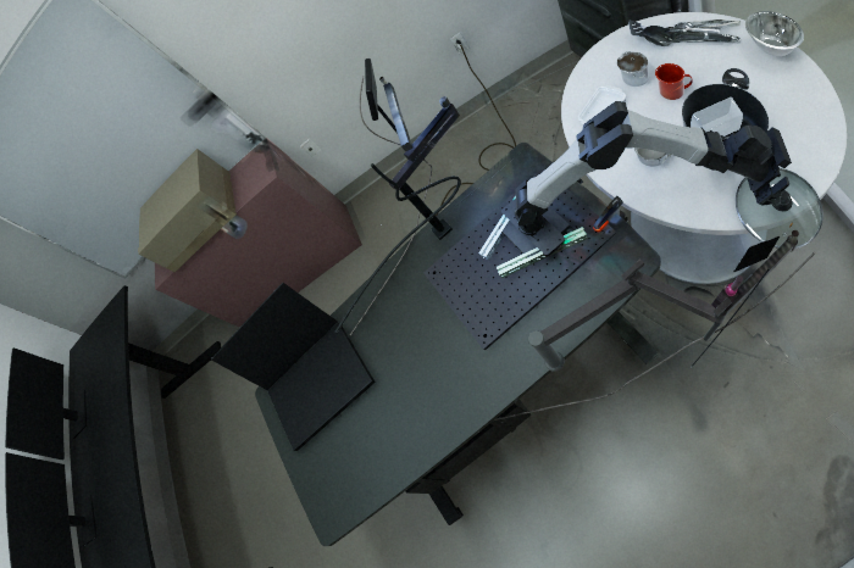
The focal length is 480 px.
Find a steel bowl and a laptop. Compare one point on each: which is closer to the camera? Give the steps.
Steel bowl: pixel (767, 35), depth ≈ 109.5 cm
Laptop: pixel (305, 404), depth ≈ 141.7 cm
Depths: 109.5 < 141.7
Answer: steel bowl
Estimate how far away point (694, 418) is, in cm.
156.5
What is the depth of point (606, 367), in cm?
178.3
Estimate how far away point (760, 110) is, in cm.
98.5
